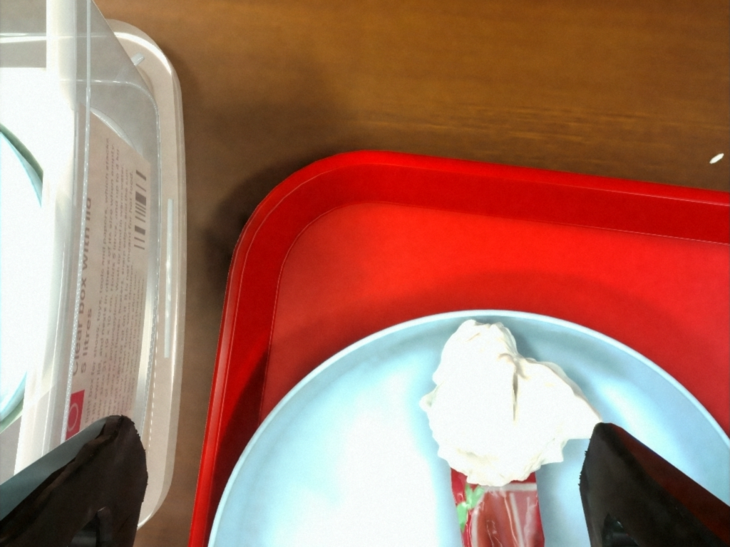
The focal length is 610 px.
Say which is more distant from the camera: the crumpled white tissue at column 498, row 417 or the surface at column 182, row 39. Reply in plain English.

From the camera's viewpoint, the farther of the crumpled white tissue at column 498, row 417 and the surface at column 182, row 39 is the surface at column 182, row 39.

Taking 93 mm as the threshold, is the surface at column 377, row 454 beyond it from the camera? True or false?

True.

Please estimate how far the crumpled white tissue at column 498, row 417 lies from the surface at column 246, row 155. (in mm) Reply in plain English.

Between the crumpled white tissue at column 498, row 417 and the surface at column 246, row 155, the distance is 133 mm.

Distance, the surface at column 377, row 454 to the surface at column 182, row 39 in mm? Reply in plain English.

The surface at column 182, row 39 lies at a distance from the surface at column 377, row 454 of about 174 mm.

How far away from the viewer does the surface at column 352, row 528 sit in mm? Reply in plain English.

The surface at column 352, row 528 is at a depth of 218 mm.

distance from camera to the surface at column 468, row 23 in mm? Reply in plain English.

Measured from the camera, the surface at column 468, row 23 is 237 mm away.

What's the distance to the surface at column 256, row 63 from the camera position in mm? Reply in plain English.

The surface at column 256, row 63 sits 237 mm from the camera.

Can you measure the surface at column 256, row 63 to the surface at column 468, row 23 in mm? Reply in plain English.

The distance of the surface at column 256, row 63 from the surface at column 468, row 23 is about 83 mm.

